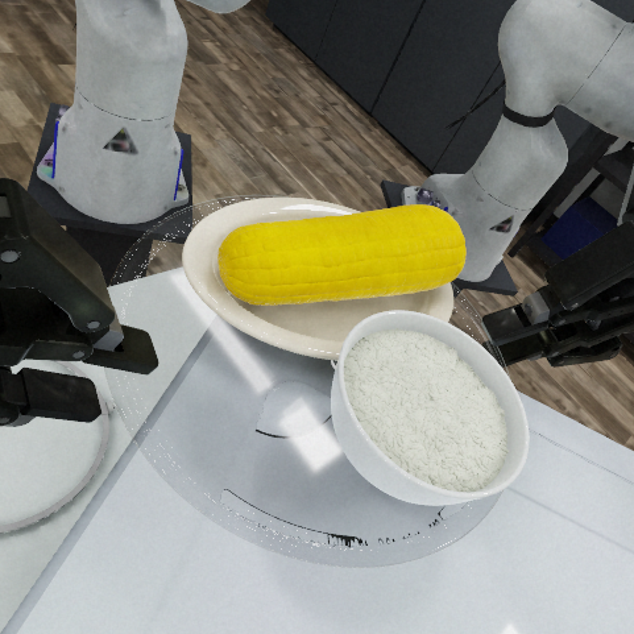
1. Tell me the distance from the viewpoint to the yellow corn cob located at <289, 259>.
0.29 meters
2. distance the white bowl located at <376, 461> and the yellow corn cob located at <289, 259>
0.12 meters
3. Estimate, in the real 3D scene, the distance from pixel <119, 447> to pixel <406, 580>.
0.34 meters
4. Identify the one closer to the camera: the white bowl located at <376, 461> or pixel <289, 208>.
the white bowl located at <376, 461>
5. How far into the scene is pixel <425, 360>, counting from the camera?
0.28 meters
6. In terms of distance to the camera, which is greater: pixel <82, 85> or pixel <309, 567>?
pixel <82, 85>
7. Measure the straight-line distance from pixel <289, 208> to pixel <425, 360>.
0.15 meters
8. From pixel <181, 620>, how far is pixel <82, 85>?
0.56 meters
